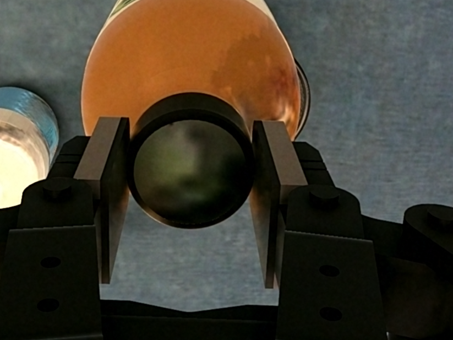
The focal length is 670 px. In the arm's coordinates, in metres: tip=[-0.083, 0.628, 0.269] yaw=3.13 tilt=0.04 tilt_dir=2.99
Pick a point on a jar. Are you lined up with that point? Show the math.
Jar: at (41, 118)
Going straight down, the gripper lands at: (177, 10)
Offset right in the image: about -0.097 m
Offset up in the image: about -0.115 m
Image right, in the arm's axes = (cos(yaw), sin(yaw)) = (cos(3.13), sin(3.13)) = (-1.000, 0.012)
Image up, in the arm's axes = (-sin(yaw), cos(yaw)) = (-0.012, -1.000)
Move = offset right * image right + offset up * image up = -0.097 * (-1.000, 0.012) + (-0.115) * (-0.012, -1.000) = (0.098, 0.114) m
New position = tip + move = (-0.083, 0.628) + (0.098, 0.114) = (0.015, 0.742) m
Length of the move = sqrt(0.098^2 + 0.114^2) = 0.150 m
Lined up (within 0.02 m)? 0.150 >= 0.02, so no
